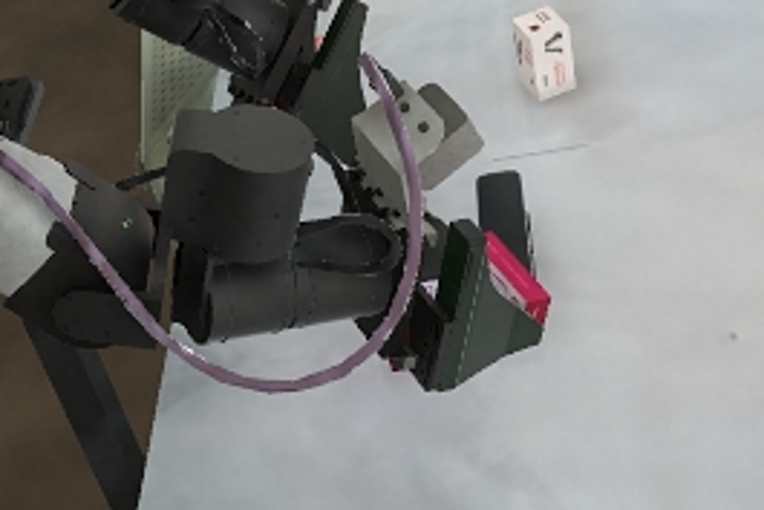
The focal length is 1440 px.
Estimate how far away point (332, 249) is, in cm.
76.5
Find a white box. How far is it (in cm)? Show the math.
Location: (546, 61)
Edges: (538, 11), (550, 97)
Size in the image = √((550 - 538)² + (97 - 11)²) = 87 px
Real size ≈ 6.8 cm
Distance from the camera = focal length · real size / size in the image = 1440 · 6.8 / 87 = 112.6 cm
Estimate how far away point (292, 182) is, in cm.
70.0
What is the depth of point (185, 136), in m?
0.70
